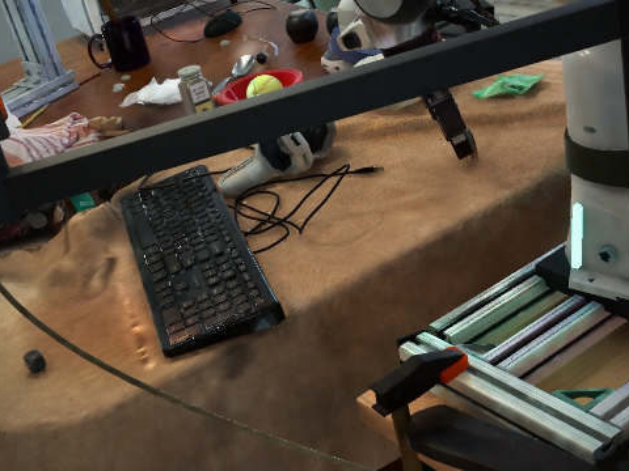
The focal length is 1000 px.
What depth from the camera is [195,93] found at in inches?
64.83

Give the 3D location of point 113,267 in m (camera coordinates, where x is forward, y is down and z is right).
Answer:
(1.285, 0.042, -0.261)

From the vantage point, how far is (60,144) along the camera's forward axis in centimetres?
171.5

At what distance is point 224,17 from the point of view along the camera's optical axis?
2.17 m

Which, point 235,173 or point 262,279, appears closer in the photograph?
point 262,279

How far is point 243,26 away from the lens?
85.80 inches

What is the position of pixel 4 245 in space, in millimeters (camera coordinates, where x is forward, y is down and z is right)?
(1410, 14, -441)

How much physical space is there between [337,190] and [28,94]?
2.891 feet

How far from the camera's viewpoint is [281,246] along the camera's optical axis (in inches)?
49.07

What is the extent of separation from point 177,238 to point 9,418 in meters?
0.34

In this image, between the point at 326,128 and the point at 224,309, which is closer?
the point at 224,309

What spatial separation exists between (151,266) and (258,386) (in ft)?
0.78

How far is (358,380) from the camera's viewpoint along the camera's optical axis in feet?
3.90

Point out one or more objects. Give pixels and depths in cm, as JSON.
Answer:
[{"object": "white controller", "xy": [260, 172], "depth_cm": 140.5}, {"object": "black cable", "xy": [300, 232], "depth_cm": 124.6}, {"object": "black keyboard", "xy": [193, 236], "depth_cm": 128.2}, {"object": "white crumpled tissue", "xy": [148, 97], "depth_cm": 183.9}, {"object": "dark mug", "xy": [130, 34], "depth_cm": 204.0}]

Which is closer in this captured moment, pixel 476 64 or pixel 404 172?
pixel 476 64

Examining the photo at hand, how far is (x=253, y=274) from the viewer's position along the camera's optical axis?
116.1 cm

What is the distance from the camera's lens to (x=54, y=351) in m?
1.15

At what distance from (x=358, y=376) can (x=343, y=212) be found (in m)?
0.22
